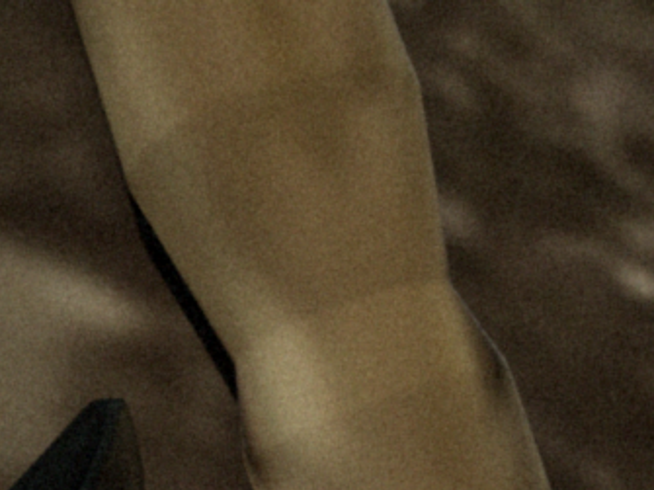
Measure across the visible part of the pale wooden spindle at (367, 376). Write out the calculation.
True span: about 2.9 cm
Edges: (240, 418), (487, 337)
Span in pixels = sqrt((487 - 240)^2 + (418 - 337)^2) = 260 px
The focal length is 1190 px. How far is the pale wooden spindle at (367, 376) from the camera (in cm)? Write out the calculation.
Distance = focal length * true span / span in pixels = 1190 * 2.9 / 260 = 13.3 cm
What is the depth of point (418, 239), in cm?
13.4
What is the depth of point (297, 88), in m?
0.13
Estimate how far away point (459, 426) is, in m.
0.13
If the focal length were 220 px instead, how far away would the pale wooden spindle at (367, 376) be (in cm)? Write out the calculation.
Distance = focal length * true span / span in pixels = 220 * 2.9 / 260 = 2.5 cm
